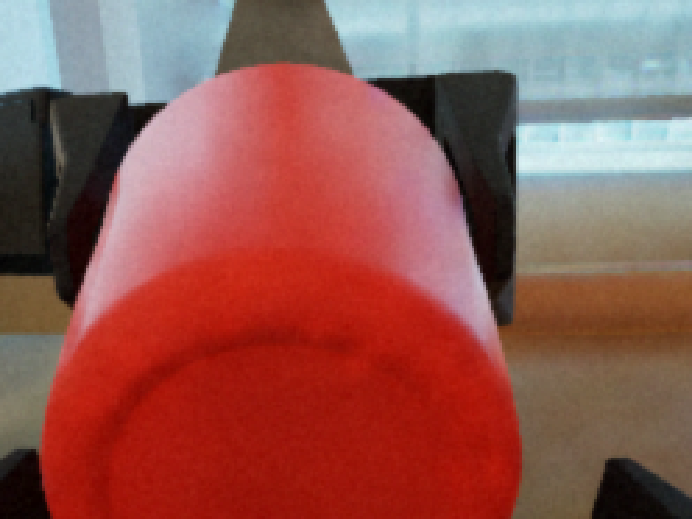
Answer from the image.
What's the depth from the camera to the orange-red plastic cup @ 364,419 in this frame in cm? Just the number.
7.4
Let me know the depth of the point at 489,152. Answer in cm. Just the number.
14.5
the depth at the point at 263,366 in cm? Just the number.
7.1
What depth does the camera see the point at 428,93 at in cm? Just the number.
19.7
